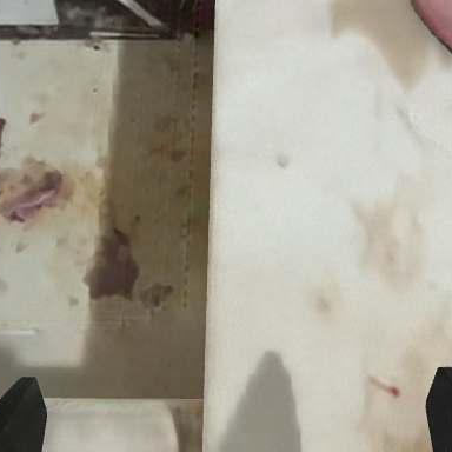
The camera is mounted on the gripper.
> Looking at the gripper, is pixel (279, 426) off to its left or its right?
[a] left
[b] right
b
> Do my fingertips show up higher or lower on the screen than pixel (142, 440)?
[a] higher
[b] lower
a
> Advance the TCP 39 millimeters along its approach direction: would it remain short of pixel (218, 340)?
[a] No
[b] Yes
b
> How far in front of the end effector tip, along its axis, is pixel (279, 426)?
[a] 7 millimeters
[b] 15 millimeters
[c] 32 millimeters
c
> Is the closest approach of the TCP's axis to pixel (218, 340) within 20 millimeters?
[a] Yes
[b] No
b
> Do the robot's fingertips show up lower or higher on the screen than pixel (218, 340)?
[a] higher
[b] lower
b
